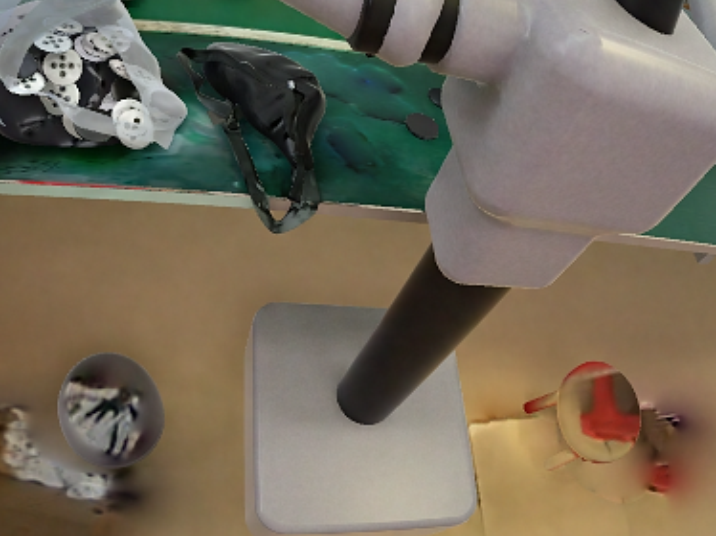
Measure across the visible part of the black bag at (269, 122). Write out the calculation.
Physical span ≈ 17.4 cm
Endpoints: (229, 143), (325, 94)
Span in pixels = sqrt((325 - 229)^2 + (143 - 94)^2) = 108 px
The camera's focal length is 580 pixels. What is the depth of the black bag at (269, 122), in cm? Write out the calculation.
Depth = focal length * physical span / span in pixels = 580 * 17.4 / 108 = 93.4 cm
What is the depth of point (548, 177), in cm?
47.9
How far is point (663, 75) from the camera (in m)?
0.394
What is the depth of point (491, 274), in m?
0.664
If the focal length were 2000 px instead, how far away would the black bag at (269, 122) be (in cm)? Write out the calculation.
Depth = focal length * physical span / span in pixels = 2000 * 17.4 / 108 = 322.2 cm
